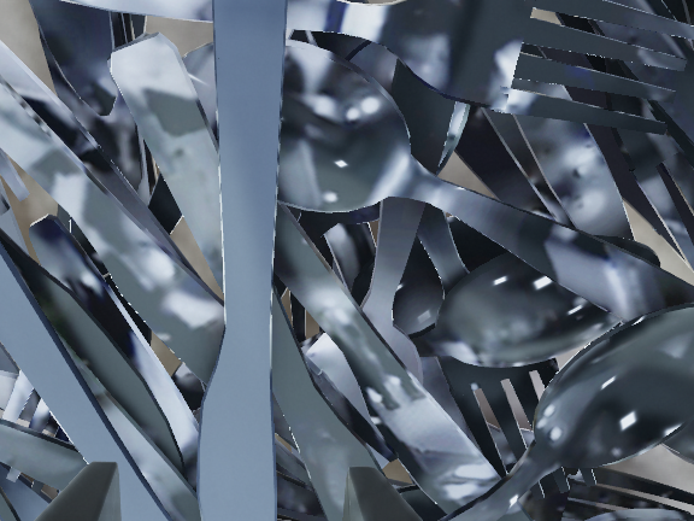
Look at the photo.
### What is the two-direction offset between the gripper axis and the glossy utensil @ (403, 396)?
38 millimetres right, then 71 millimetres down

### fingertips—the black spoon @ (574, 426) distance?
153 millimetres

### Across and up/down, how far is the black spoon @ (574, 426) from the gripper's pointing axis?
76 millimetres right, then 74 millimetres down

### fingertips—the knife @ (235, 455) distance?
133 millimetres

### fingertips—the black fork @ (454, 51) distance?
129 millimetres

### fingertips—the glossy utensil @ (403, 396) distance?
142 millimetres

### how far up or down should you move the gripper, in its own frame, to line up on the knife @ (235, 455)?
80 millimetres down

